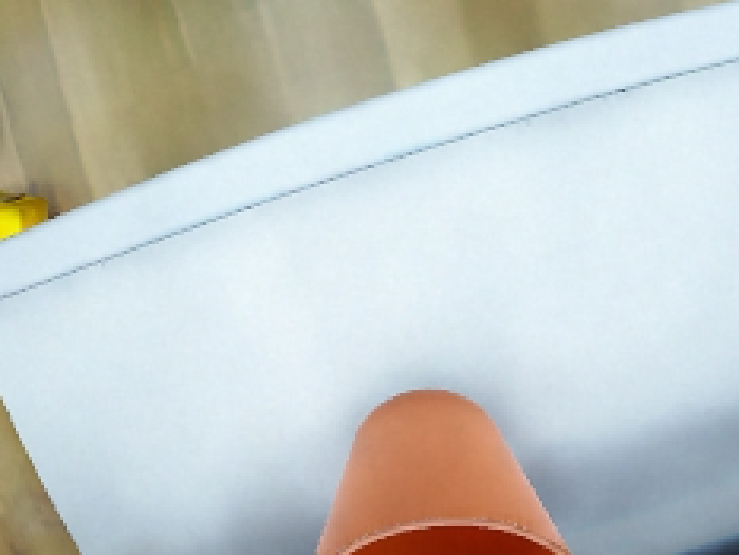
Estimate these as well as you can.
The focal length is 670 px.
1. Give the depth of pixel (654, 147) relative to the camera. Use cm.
11.5
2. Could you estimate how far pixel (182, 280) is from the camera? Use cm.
12.5
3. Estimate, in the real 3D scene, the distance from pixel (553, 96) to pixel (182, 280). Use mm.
76
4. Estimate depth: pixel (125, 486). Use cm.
13.8
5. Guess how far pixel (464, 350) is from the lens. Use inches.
4.9
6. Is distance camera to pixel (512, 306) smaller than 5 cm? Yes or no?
no
